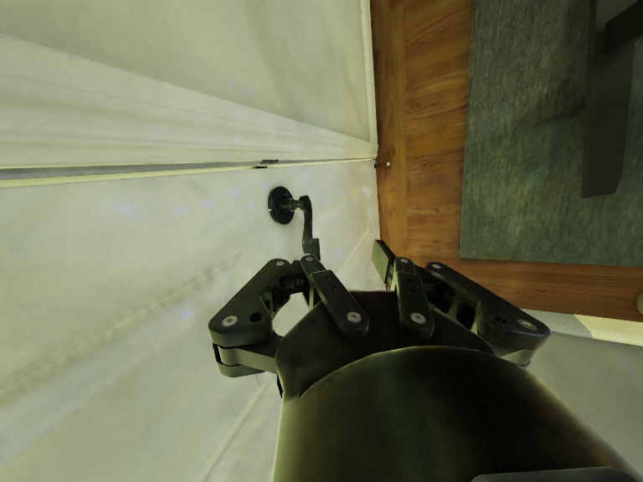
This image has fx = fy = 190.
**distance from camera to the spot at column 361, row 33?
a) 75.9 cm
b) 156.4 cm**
a

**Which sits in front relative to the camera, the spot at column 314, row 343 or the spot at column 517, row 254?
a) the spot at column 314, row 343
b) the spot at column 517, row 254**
a

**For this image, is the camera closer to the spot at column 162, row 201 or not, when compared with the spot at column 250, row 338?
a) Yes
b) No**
b

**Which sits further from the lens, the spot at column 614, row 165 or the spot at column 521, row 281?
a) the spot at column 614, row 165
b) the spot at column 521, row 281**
b

